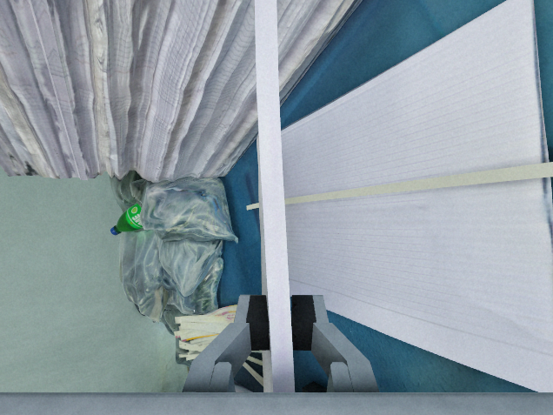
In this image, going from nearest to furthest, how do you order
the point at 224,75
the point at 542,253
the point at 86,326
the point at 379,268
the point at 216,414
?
1. the point at 216,414
2. the point at 542,253
3. the point at 379,268
4. the point at 224,75
5. the point at 86,326

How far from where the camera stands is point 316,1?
0.958ft

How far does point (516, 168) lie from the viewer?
17.7 centimetres

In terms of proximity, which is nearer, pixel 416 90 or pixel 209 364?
pixel 209 364

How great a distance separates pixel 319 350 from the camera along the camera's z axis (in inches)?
3.84

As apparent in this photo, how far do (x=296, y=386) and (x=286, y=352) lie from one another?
0.465m

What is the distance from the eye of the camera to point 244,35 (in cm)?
31.9

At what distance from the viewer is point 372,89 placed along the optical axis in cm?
28.2

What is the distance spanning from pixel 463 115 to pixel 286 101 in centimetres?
30.5

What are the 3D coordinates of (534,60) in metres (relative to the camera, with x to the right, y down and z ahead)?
(0.187, -0.106, 0.174)

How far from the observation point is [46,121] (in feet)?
1.276

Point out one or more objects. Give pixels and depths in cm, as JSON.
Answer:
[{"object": "cream strips", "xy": [184, 319], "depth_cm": 81.0}, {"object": "cream strip", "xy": [519, 174], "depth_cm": 17.6}]

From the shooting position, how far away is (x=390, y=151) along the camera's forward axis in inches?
10.48

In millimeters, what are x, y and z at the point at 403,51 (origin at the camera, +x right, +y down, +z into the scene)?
(141, -171, 270)

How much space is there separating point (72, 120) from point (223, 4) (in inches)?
11.69

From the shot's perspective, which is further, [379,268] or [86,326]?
[86,326]

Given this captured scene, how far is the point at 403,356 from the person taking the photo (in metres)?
0.278

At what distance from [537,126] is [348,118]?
0.584ft
